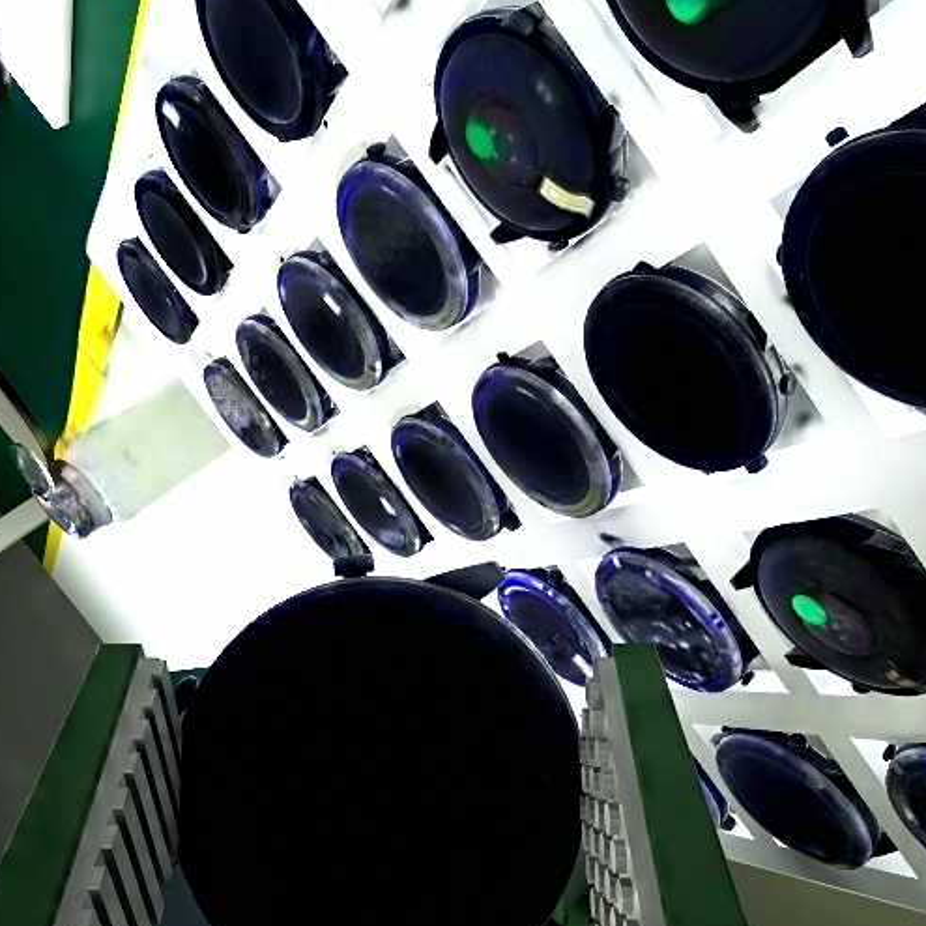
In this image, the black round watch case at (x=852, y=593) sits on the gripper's right.
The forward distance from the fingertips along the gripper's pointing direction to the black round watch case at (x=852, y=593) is 8.0 cm.
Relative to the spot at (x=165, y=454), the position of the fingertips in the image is lower.
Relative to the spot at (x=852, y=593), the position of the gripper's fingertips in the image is lower.
